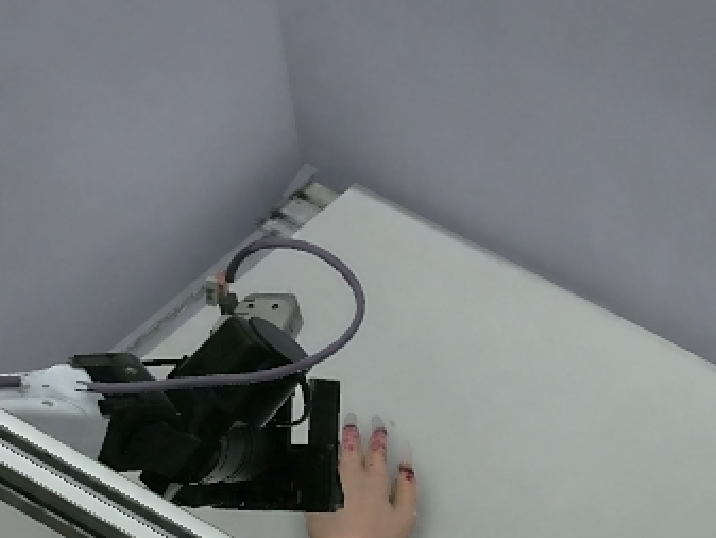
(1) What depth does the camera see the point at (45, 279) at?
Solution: 3.70m.
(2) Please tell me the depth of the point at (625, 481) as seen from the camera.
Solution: 3.56m.
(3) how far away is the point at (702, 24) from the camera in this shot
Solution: 3.41m.
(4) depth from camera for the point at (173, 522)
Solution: 2.15m.
